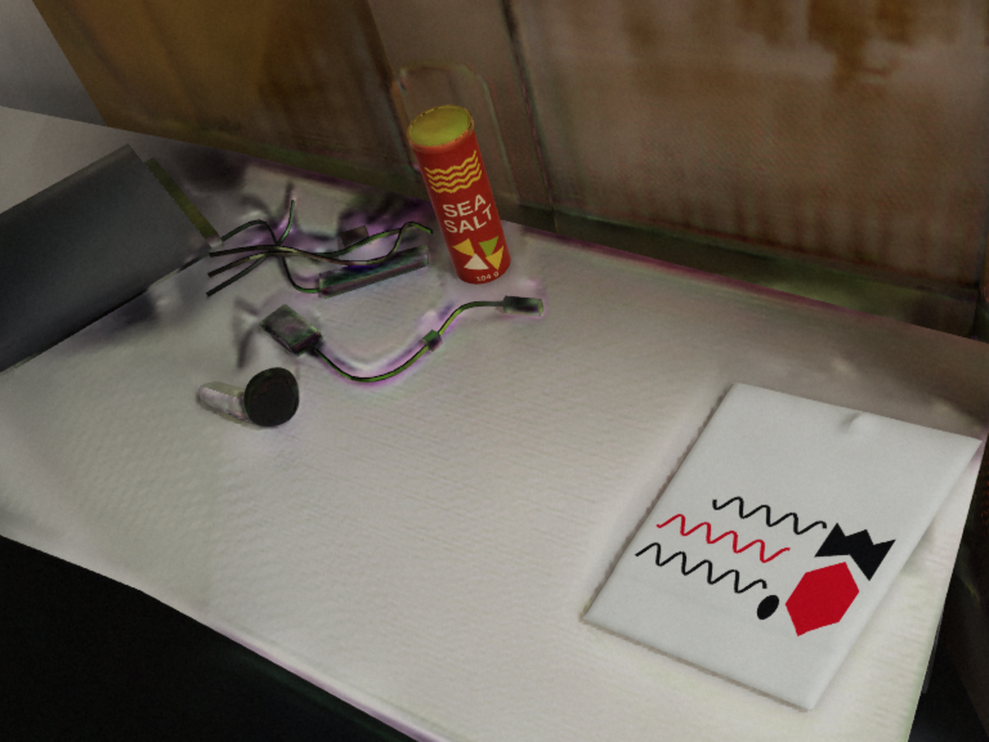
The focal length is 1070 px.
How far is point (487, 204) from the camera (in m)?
1.200
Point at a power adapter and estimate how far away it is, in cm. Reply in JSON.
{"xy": [294, 338], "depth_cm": 125.2}
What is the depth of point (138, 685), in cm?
101.4
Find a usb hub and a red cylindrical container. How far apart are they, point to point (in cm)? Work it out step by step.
Usb hub: pixel (350, 278), depth: about 130.4 cm
Red cylindrical container: pixel (478, 259), depth: about 124.1 cm
Offset across the image: about 15.7 cm
Depth offset = 130.4 - 124.1 = 6.3 cm
Straight-line distance = sqrt(offset across the image^2 + depth offset^2) = sqrt(15.7^2 + 6.3^2) = 16.9 cm
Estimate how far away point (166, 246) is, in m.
1.338
